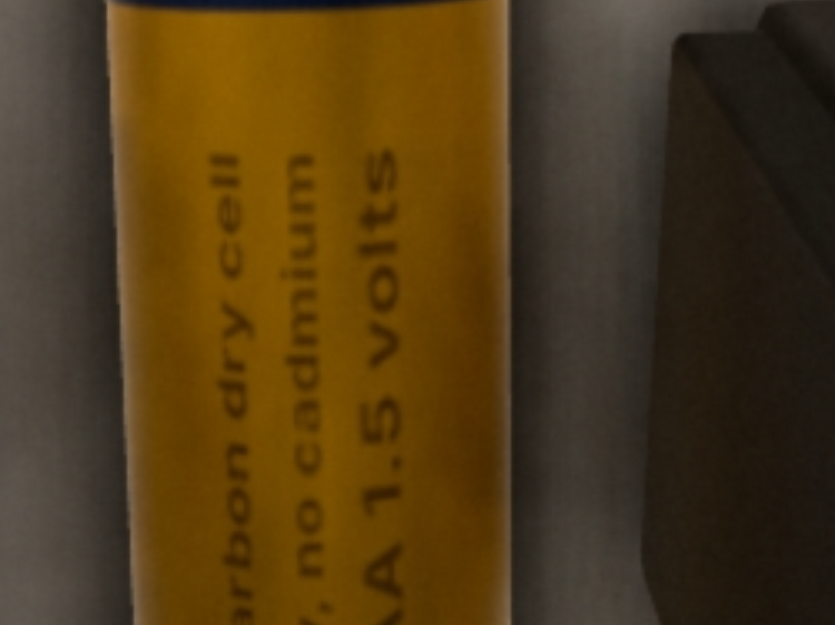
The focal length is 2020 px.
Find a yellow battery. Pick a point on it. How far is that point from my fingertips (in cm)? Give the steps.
Where the fingertips would meet: pixel (267, 323), depth ≈ 7.5 cm
Yellow battery: pixel (268, 105), depth ≈ 6.5 cm
Forward = object depth - fingertip depth = 6.5 - 7.5 = -1.0 cm
Right of the fingertips ≈ 0.0 cm
Down from the fingertips ≈ -0.7 cm
Straight-line distance = √(forward² + right² + down²) = √((-1.0)² + 0.0² + (-0.7)²) = 1.2 cm
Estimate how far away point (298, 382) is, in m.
0.067
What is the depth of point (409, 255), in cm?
6.7
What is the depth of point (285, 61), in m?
0.065
